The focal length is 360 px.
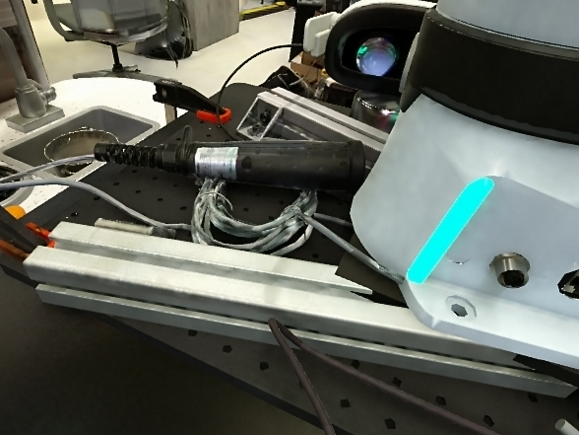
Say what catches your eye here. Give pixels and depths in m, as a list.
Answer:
- grey cable (277, 235): 0.278 m
- black cylinder (316, 162): 0.310 m

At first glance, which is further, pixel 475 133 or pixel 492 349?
pixel 492 349

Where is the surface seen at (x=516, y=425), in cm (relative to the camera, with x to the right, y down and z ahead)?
(12.6, 11.5, 21.3)

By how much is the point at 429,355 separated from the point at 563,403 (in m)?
0.08

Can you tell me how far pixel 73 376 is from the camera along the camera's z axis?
0.21 meters

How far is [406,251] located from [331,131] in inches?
7.88

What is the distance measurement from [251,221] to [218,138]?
0.15 metres

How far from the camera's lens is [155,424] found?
0.662ft

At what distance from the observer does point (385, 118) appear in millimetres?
432

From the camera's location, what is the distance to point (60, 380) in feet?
0.70

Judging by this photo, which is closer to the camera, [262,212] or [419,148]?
[419,148]

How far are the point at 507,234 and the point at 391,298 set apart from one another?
7.1cm

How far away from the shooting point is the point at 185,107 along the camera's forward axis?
1.499 ft

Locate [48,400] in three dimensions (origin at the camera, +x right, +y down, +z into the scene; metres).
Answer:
(-0.138, 0.104, 0.204)

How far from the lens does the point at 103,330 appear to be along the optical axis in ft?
0.78

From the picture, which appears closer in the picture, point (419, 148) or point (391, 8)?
point (419, 148)

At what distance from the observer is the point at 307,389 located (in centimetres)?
16.6

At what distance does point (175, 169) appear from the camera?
32.9cm
